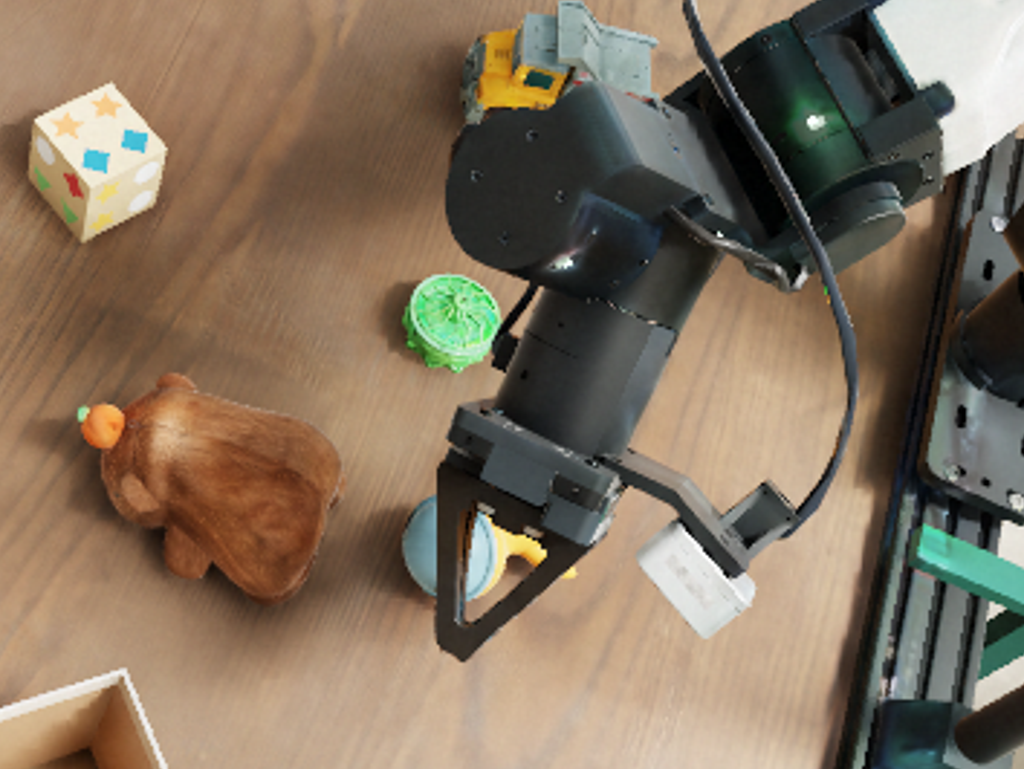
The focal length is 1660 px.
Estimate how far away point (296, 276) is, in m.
0.904
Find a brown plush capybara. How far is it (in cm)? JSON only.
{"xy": [258, 487], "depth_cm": 75.6}
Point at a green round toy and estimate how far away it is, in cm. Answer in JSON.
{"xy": [446, 310], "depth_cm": 88.6}
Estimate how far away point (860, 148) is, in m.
0.569
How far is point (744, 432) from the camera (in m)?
0.930
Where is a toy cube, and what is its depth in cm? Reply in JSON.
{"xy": [79, 157], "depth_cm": 84.3}
